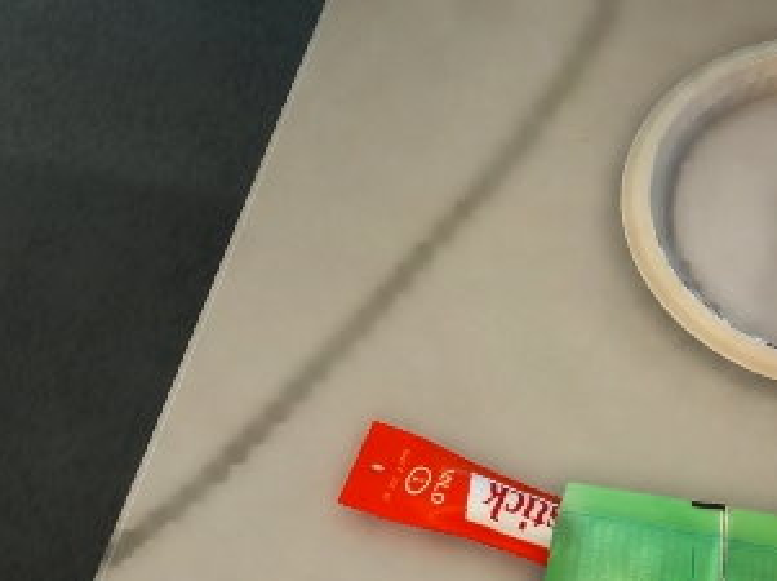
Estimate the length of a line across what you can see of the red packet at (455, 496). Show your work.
Physical span ≈ 7.1 cm
Endpoints: (356, 461), (552, 531)
Apparent span = sqrt((552 - 356)^2 + (531 - 461)^2) = 208 px
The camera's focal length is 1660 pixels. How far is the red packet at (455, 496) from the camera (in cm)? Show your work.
Depth = focal length * physical span / apparent span = 1660 * 7.1 / 208 = 56.7 cm
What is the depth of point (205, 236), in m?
1.658
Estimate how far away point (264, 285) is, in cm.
60.5
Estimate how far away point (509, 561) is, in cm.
55.1
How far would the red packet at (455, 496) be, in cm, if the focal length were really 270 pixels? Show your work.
Depth = focal length * physical span / apparent span = 270 * 7.1 / 208 = 9.2 cm
